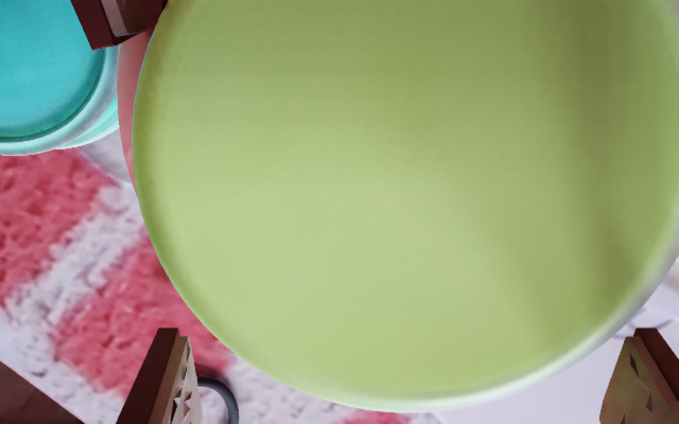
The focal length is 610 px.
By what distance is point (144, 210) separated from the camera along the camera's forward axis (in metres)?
0.089

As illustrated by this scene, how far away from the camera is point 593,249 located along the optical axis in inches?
3.61

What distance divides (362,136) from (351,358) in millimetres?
36

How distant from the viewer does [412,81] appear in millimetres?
83

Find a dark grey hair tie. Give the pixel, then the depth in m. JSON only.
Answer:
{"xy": [232, 411], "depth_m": 0.257}

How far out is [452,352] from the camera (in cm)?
9.8

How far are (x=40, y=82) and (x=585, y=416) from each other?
0.784ft

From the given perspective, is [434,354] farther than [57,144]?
No

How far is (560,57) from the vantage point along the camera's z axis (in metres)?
0.082

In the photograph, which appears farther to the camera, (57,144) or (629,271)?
(57,144)

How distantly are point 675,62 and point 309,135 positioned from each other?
50mm

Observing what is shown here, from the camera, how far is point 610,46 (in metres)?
0.082

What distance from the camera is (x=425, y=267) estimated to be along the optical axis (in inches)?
3.64

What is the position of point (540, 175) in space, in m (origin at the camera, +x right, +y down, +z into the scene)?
(0.029, -0.005, 0.088)

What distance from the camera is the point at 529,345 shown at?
0.319ft

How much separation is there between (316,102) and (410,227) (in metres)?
0.023

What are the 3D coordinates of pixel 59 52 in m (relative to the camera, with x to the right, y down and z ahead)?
(-0.066, -0.038, 0.145)
